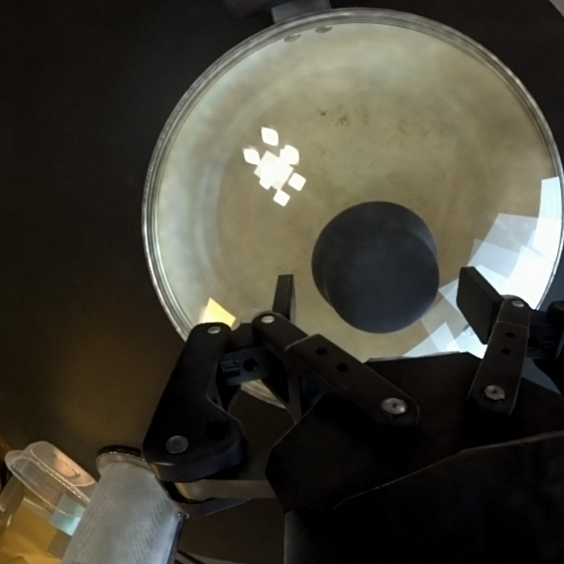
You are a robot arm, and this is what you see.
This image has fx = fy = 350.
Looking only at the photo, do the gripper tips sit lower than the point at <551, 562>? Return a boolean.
False.
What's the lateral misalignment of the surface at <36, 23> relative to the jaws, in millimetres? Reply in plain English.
Looks like 281mm left.
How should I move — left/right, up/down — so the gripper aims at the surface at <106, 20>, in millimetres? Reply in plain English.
You'd go 198mm left and 175mm up.
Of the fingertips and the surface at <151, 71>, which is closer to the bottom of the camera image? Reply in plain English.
The fingertips are closer to the bottom edge than the surface at <151, 71>.
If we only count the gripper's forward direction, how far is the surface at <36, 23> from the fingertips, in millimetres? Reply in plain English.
Still 103mm.
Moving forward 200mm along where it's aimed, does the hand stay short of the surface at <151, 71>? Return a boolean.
false
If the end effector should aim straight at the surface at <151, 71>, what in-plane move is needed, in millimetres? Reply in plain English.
154mm left and 123mm up, roughly.
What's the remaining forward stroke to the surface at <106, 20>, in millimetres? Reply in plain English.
About 103mm along the axis.
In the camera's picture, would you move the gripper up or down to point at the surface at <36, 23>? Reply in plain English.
Needs to go up.
